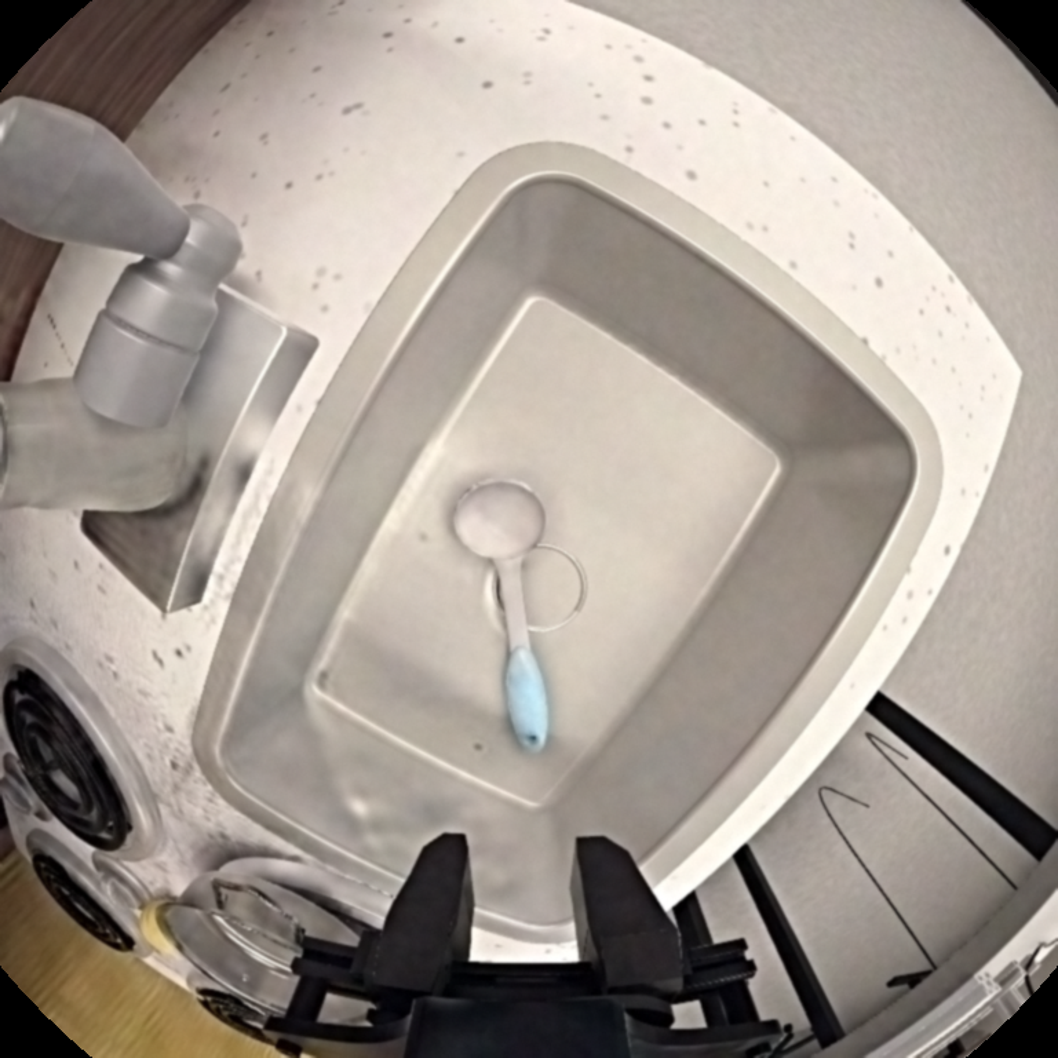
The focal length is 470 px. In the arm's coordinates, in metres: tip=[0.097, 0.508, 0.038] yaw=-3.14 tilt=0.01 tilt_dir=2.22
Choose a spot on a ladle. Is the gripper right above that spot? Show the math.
Ladle: pixel (511, 526)
Going straight down, the gripper lands at: (524, 705)
Gap right in the image: about -0.005 m
Gap up in the image: about 0.078 m
Image right, in the arm's axes = (cos(yaw), sin(yaw)) = (cos(-3.14), sin(-3.14)) = (-1.000, -0.002)
Image up, in the arm's axes = (-sin(yaw), cos(yaw)) = (0.002, -1.000)
Move = gap right * image right + gap up * image up = -0.005 * (-1.000, -0.002) + 0.078 * (0.002, -1.000) = (0.005, -0.078) m
New position = tip + move = (0.097, 0.508) + (0.005, -0.078) = (0.102, 0.430) m
Distance to move = sqrt(0.005^2 + (-0.078)^2) = 0.078 m
Lined up (within 0.02 m)? 0.078 >= 0.02, so no
